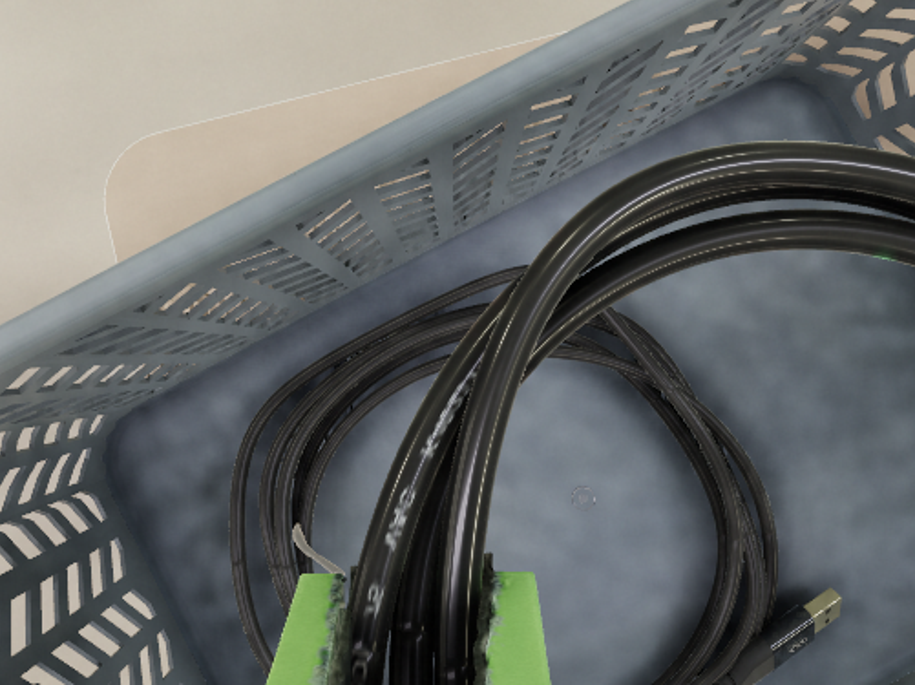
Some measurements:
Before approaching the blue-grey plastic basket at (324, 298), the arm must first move 35mm left and 20mm up.
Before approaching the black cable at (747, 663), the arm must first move 100mm right and 91mm down.
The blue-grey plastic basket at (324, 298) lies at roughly 244mm from the camera.
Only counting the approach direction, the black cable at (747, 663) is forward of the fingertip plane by 111mm.
